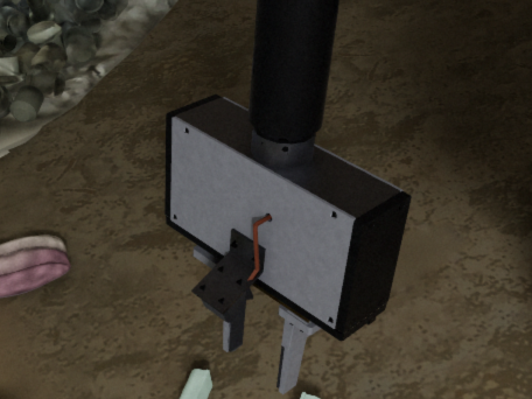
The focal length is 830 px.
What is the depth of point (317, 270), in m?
0.46
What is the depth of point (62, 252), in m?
0.87
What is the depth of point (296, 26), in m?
0.41
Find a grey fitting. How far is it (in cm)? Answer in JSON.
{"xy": [34, 35], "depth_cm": 113.7}
